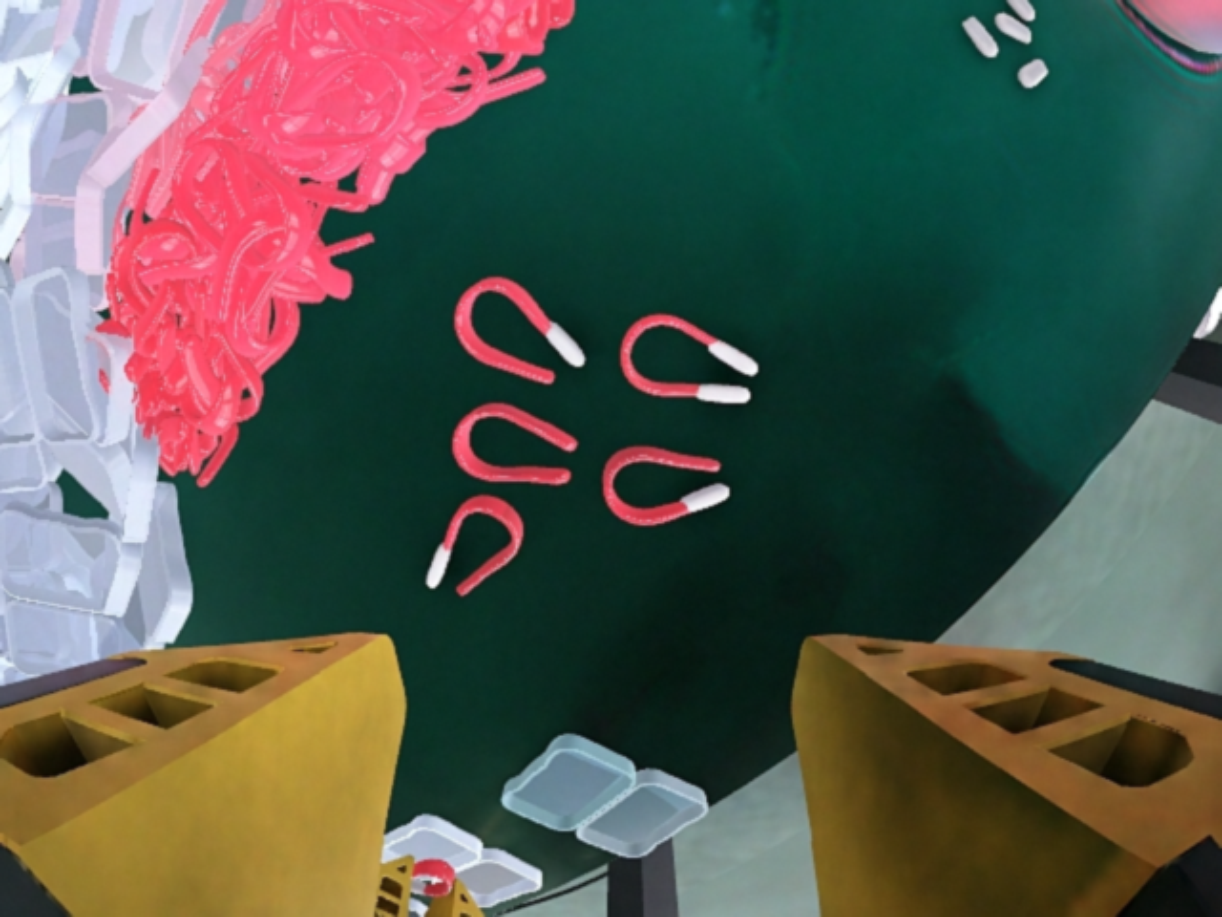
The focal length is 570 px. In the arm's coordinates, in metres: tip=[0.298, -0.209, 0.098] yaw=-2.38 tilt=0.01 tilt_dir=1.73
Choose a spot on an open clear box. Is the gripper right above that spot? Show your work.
Open clear box: pixel (663, 807)
Where the gripper would land: (606, 445)
Gap right in the picture: about 0.024 m
Gap up in the picture: about -0.171 m
Picture right, in the arm's axes = (cos(yaw), sin(yaw)) = (cos(-2.38), sin(-2.38)) = (-0.724, -0.690)
Picture up, in the arm's axes = (-sin(yaw), cos(yaw)) = (0.690, -0.724)
Move = gap right * picture right + gap up * picture up = 0.024 * (-0.724, -0.690) + (-0.171) * (0.690, -0.724) = (-0.135, 0.107) m
New position = tip + move = (0.298, -0.209) + (-0.135, 0.107) = (0.163, -0.102) m
Distance to move = sqrt((-0.135)^2 + 0.107^2) = 0.172 m
Lined up (within 0.02 m)? 0.172 >= 0.02, so no
